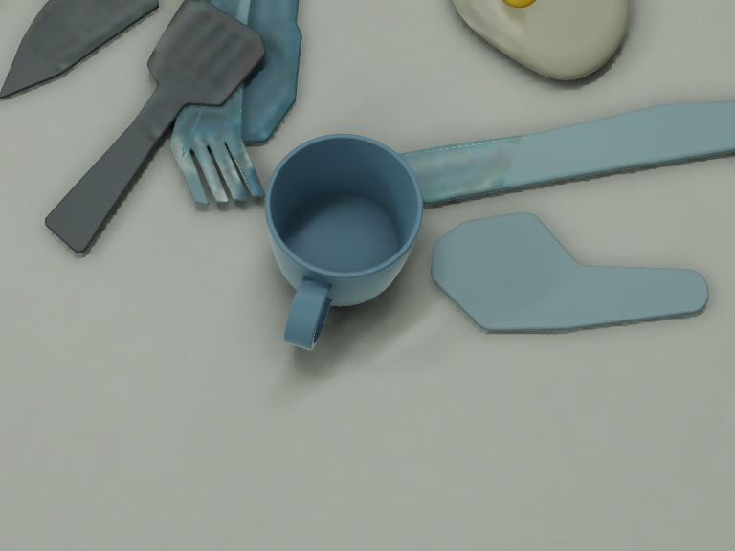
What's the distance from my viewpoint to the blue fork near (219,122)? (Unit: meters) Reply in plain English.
The blue fork near (219,122) sits about 0.837 meters away.

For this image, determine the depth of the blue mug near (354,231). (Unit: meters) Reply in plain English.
0.825 meters from the camera.

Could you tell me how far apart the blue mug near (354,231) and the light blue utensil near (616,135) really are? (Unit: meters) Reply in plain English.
I'd say 0.110 meters.

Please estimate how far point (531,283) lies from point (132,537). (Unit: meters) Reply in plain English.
Approximately 0.176 meters.

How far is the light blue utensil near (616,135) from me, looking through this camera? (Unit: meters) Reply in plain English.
About 0.845 meters.

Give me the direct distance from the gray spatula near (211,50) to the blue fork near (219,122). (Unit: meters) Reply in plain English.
I'd say 0.031 meters.

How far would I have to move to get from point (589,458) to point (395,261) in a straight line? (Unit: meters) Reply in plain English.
About 0.102 meters apart.

